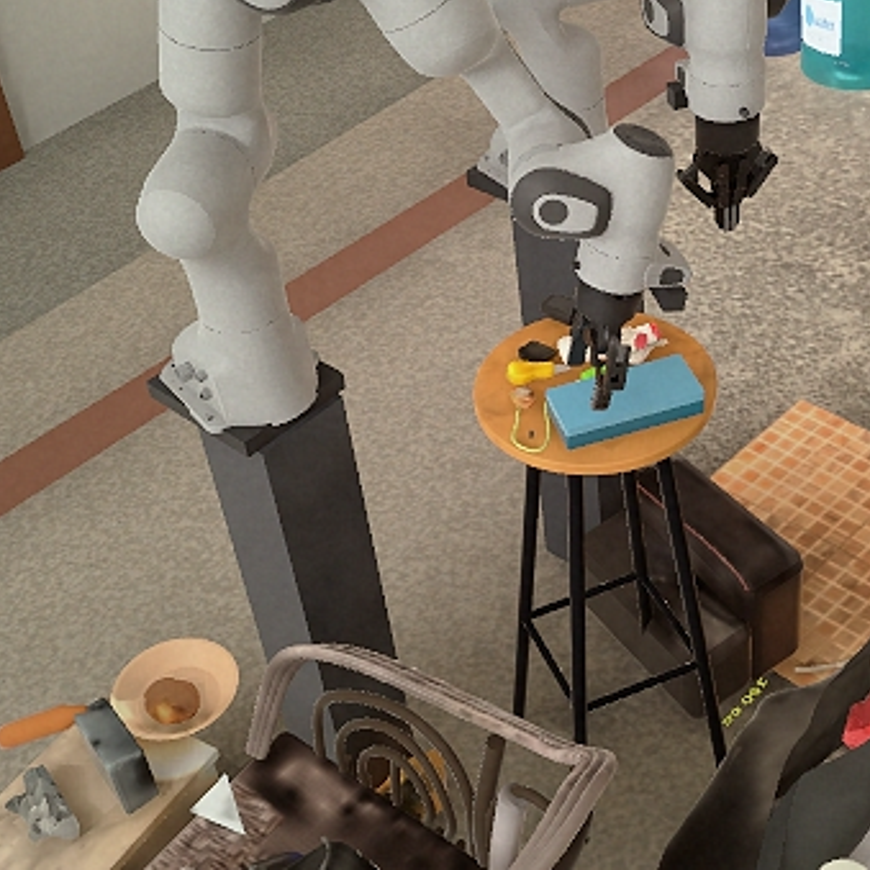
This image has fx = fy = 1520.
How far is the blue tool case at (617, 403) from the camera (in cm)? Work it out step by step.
Real size ≈ 18.6 cm
Endpoints: (551, 421), (698, 382)
Size in the image = √((698 - 551)² + (421 - 382)²) = 152 px
Distance from the camera = focal length · real size / size in the image = 1520 · 18.6 / 152 = 186.0 cm
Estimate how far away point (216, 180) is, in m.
1.680
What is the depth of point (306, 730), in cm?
236.0
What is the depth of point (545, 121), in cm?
172.0
